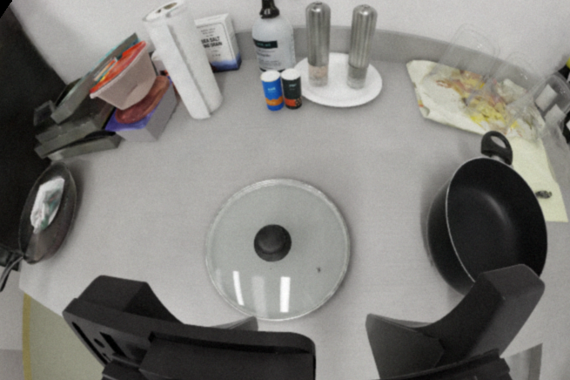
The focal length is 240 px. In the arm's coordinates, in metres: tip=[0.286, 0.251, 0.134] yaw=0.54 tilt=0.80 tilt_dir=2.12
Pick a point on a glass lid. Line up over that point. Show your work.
Glass lid: at (279, 232)
Spot straight below the gripper: (312, 310)
Error right in the image ~ -0.045 m
Error up in the image ~ 0.116 m
Image right, in the arm's axes = (cos(yaw), sin(yaw)) = (cos(0.54), sin(0.54)) = (0.858, 0.514)
Image up, in the arm's axes = (-sin(yaw), cos(yaw)) = (-0.514, 0.858)
Move = error right * image right + error up * image up = -0.045 * (0.858, 0.514) + 0.116 * (-0.514, 0.858) = (-0.098, 0.076) m
Goal = tip + move = (0.286, 0.251) + (-0.098, 0.076) = (0.188, 0.327) m
Length of the move = sqrt((-0.098)**2 + 0.076**2) = 0.124 m
Lined up before moving (within 0.02 m)? 0.124 >= 0.02, so no
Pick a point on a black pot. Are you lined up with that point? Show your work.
Black pot: at (467, 235)
Spot straight below the gripper: (312, 310)
Error right in the image ~ 0.303 m
Error up in the image ~ 0.105 m
Image right, in the arm's axes = (cos(yaw), sin(yaw)) = (cos(0.54), sin(0.54)) = (0.858, 0.514)
Image up, in the arm's axes = (-sin(yaw), cos(yaw)) = (-0.514, 0.858)
Move = error right * image right + error up * image up = 0.303 * (0.858, 0.514) + 0.105 * (-0.514, 0.858) = (0.206, 0.246) m
Goal = tip + move = (0.286, 0.251) + (0.206, 0.246) = (0.492, 0.497) m
Length of the move = sqrt(0.206**2 + 0.246**2) = 0.321 m
Lined up (within 0.02 m)? 0.321 >= 0.02, so no
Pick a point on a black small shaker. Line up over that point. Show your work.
Black small shaker: at (292, 88)
Spot straight below the gripper: (312, 310)
Error right in the image ~ -0.025 m
Error up in the image ~ 0.416 m
Image right, in the arm's axes = (cos(yaw), sin(yaw)) = (cos(0.54), sin(0.54)) = (0.858, 0.514)
Image up, in the arm's axes = (-sin(yaw), cos(yaw)) = (-0.514, 0.858)
Move = error right * image right + error up * image up = -0.025 * (0.858, 0.514) + 0.416 * (-0.514, 0.858) = (-0.235, 0.344) m
Goal = tip + move = (0.286, 0.251) + (-0.235, 0.344) = (0.051, 0.595) m
Length of the move = sqrt((-0.235)**2 + 0.344**2) = 0.417 m
Lined up before moving (within 0.02 m)? 0.417 >= 0.02, so no
